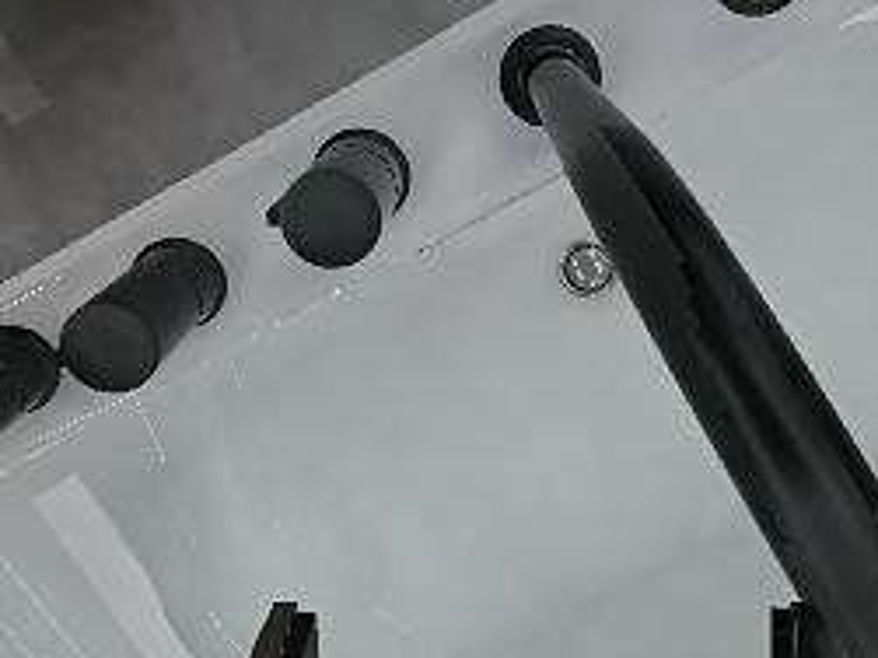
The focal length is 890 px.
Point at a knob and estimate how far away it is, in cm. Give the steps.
Position in the image: (348, 173)
Opposite edges: (311, 168), (377, 241)
Span in pixels = √((377 − 311)² + (241 − 168)²) = 98 px
Real span ≈ 3.7 cm
Depth = focal length × real span / span in pixels = 890 × 3.7 / 98 = 33.6 cm
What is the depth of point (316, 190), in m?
0.334
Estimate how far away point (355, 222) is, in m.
0.337
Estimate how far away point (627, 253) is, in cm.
18.0
